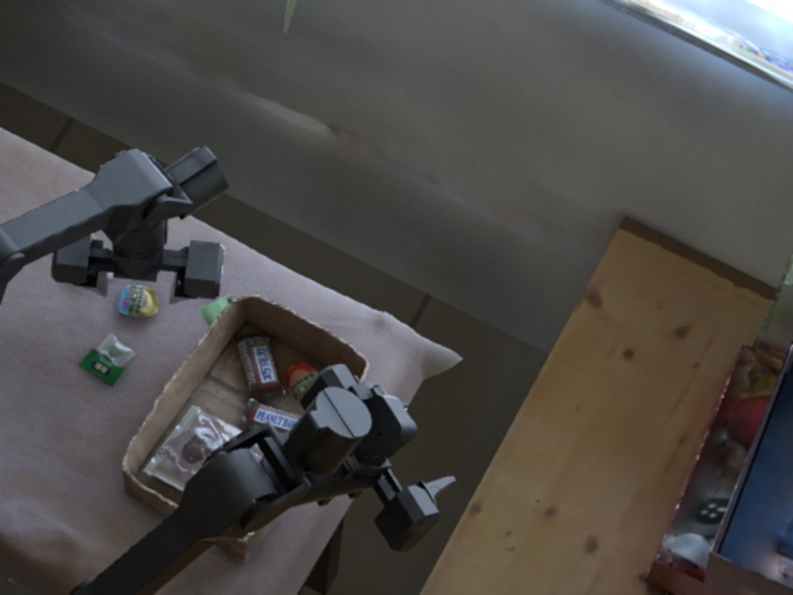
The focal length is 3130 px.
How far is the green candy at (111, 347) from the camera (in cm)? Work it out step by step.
Real size ~ 3.6 cm
Edges: (103, 340), (127, 360)
Apparent size = sqrt((127 - 103)**2 + (360 - 340)**2) = 31 px
Distance from the camera = focal length * real size / apparent size = 3130 * 3.6 / 31 = 363.5 cm
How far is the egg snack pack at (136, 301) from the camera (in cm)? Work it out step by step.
Real size ~ 4.3 cm
Edges: (118, 301), (157, 301)
Apparent size = 157 - 118 = 39 px
Distance from the camera = focal length * real size / apparent size = 3130 * 4.3 / 39 = 345.1 cm
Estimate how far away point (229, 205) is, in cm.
443.7
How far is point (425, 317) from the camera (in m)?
4.375
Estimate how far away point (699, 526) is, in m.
3.691
